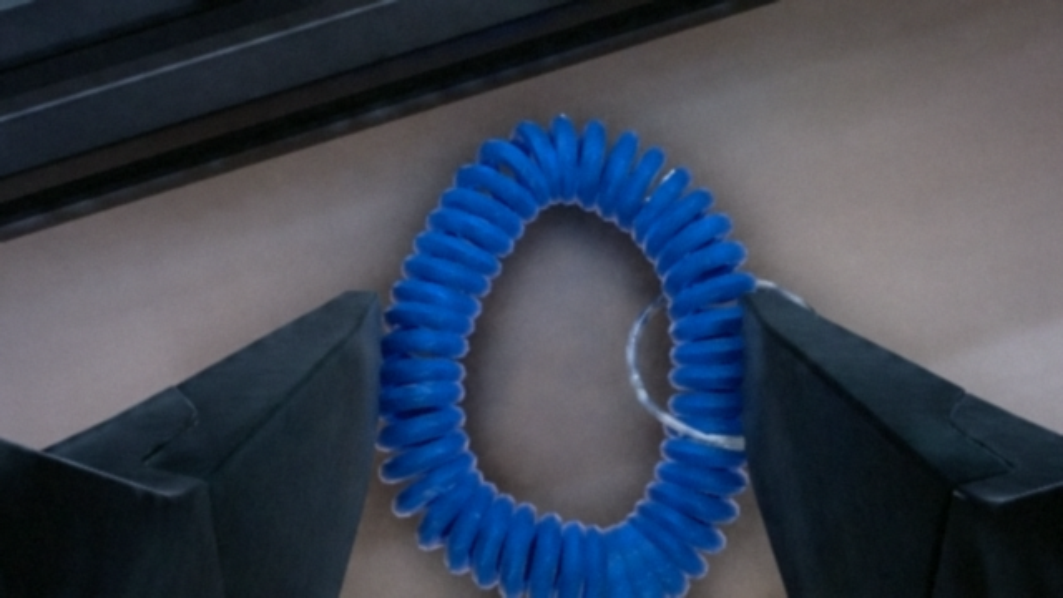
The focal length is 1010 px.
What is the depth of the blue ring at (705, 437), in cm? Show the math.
True size ≈ 5.4 cm
Edges: (493, 586), (662, 149)
Apparent size = sqrt((662 - 493)^2 + (586 - 149)^2) = 469 px
Depth = focal length * true size / apparent size = 1010 * 5.4 / 469 = 11.6 cm
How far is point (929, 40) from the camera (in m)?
0.14
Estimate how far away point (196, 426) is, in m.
0.07
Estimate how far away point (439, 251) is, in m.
0.12
